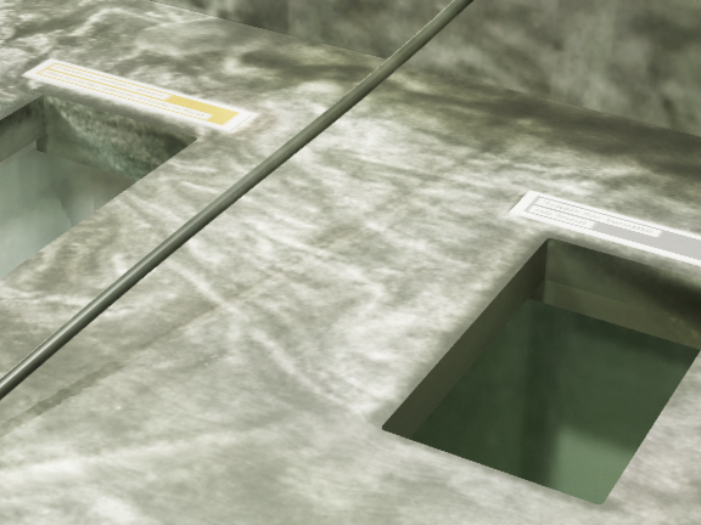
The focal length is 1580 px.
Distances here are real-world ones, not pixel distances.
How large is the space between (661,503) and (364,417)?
16.3 cm

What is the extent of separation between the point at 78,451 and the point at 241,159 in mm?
326

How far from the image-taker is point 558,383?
44.49 inches

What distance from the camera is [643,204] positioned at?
3.420 ft

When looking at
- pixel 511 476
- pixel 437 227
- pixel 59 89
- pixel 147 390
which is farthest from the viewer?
pixel 59 89

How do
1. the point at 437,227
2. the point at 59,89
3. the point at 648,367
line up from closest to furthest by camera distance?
1. the point at 437,227
2. the point at 648,367
3. the point at 59,89

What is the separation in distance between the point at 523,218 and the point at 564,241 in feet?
0.120

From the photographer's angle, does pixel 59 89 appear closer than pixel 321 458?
No

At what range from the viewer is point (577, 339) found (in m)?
1.109

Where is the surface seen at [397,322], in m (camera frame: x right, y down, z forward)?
(0.027, 0.035, 0.918)

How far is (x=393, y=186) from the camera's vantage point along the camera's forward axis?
1057 mm

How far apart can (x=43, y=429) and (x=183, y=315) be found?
12.6 centimetres

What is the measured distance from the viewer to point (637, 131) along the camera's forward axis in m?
1.133

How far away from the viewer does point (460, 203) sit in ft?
3.410

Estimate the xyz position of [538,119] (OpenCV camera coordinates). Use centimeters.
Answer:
(13.7, -10.4, 114.7)

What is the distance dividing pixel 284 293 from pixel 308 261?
0.127 ft

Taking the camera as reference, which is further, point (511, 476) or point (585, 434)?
point (585, 434)

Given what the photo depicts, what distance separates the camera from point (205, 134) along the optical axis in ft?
3.665

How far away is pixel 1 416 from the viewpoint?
2.747 feet

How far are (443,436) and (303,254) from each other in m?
0.145

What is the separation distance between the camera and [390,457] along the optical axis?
2.666ft

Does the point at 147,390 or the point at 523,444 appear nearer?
the point at 147,390

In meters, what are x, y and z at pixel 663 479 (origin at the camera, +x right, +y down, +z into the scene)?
(0.160, 0.111, 0.801)
